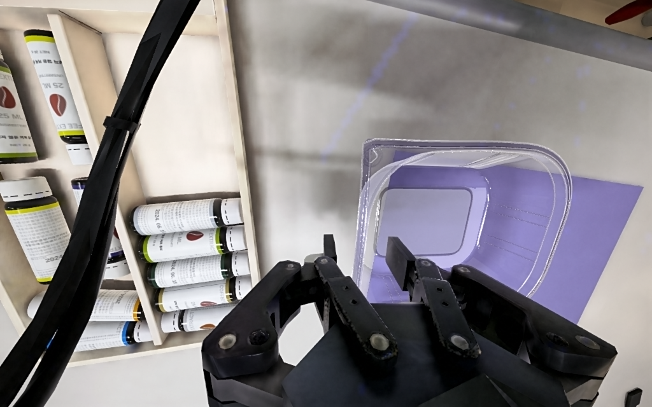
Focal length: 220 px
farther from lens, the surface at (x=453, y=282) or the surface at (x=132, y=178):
the surface at (x=132, y=178)
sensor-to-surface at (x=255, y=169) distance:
193 millimeters
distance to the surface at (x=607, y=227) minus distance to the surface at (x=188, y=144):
100 millimeters
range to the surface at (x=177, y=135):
175 millimeters
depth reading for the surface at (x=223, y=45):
143 millimeters
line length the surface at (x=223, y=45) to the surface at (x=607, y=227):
457 millimeters
